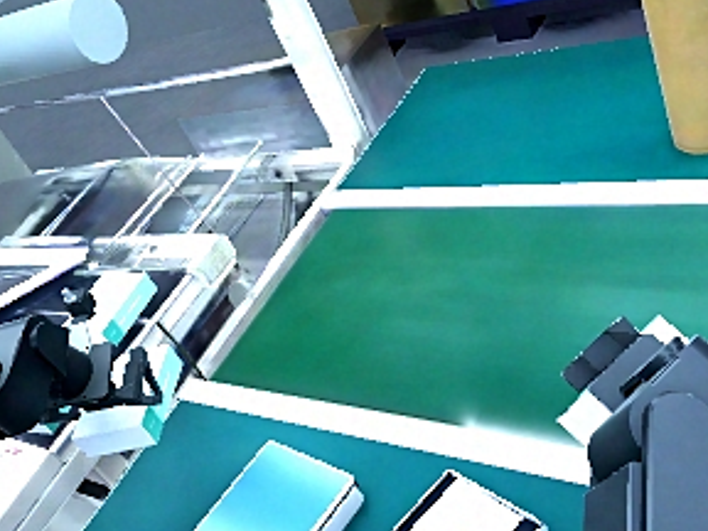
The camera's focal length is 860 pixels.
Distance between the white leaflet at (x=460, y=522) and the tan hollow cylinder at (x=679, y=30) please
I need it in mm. 634
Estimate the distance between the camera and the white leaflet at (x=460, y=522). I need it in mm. 842
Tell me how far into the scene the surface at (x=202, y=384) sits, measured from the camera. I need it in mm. 1223
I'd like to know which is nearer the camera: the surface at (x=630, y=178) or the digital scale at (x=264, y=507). digital scale at (x=264, y=507)
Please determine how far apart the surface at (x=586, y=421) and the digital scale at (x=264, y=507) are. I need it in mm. 383
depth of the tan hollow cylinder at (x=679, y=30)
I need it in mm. 1068
